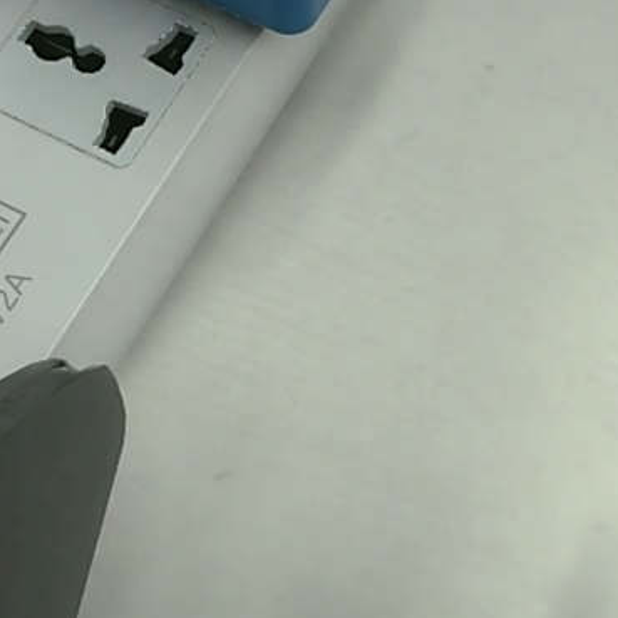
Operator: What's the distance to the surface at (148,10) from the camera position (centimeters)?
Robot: Approx. 23.5 cm.
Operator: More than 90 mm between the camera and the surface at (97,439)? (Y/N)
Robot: Y.
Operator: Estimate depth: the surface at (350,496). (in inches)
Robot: Approx. 9.1 in.
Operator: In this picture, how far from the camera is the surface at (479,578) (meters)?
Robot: Approx. 0.223 m.
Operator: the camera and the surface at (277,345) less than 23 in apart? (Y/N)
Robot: Y.
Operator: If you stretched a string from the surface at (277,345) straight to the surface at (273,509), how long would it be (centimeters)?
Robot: Approx. 3.3 cm.
